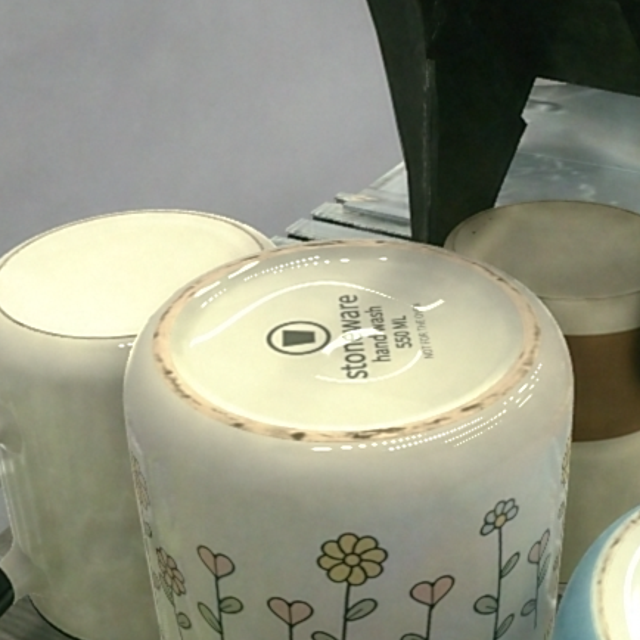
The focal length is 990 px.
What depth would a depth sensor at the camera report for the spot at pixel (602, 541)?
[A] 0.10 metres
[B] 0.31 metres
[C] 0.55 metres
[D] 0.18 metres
[D]
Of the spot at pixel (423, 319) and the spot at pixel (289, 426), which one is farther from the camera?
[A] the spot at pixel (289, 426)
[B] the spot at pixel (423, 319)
[B]
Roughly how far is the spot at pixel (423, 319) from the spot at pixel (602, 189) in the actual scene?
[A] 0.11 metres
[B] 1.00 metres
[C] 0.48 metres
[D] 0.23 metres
[C]
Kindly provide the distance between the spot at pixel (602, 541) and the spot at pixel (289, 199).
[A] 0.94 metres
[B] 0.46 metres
[B]
